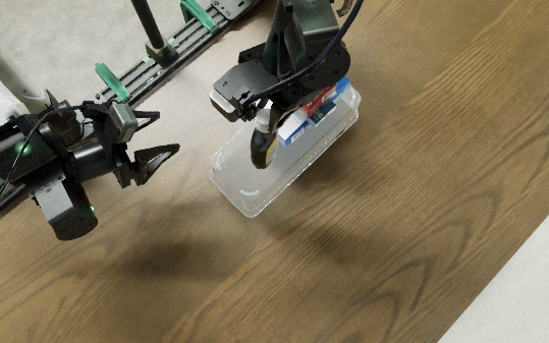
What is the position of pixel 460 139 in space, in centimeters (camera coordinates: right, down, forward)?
(38.5, -6.5, 92.7)

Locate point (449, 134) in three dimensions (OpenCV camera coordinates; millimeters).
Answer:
(363, -76, 929)

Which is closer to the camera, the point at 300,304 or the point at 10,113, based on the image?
the point at 10,113

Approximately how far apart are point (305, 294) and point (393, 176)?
29.2cm

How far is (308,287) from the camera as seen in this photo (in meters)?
0.85

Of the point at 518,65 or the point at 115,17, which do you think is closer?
the point at 518,65

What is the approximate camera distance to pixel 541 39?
3.238ft

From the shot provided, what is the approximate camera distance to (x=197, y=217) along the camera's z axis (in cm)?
87.9

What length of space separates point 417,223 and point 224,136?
0.42 m

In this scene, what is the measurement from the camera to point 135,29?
180.3 centimetres

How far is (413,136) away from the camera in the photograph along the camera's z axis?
927 millimetres

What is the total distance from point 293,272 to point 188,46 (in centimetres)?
51.3

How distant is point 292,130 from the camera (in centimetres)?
79.0

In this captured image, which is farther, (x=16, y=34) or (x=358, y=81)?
(x=16, y=34)

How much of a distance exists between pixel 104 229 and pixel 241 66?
1.640ft

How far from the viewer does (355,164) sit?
910mm

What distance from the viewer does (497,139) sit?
92.8cm
